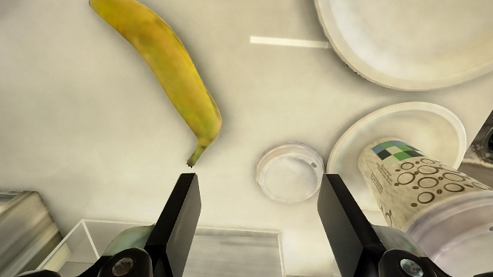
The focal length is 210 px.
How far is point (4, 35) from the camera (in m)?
0.208
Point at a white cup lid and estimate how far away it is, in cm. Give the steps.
Position in the image: (305, 168)
Endpoints: (259, 187), (321, 156)
Apparent span = sqrt((321 - 259)^2 + (187 - 156)^2) = 69 px
Real span: about 8.3 cm
Depth = focal length * real span / apparent span = 210 * 8.3 / 69 = 25.3 cm
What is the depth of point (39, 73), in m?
0.224
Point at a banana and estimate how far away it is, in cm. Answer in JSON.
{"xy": [200, 110], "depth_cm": 20.3}
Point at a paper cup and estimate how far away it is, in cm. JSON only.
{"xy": [402, 190], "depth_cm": 17.8}
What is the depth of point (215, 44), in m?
0.207
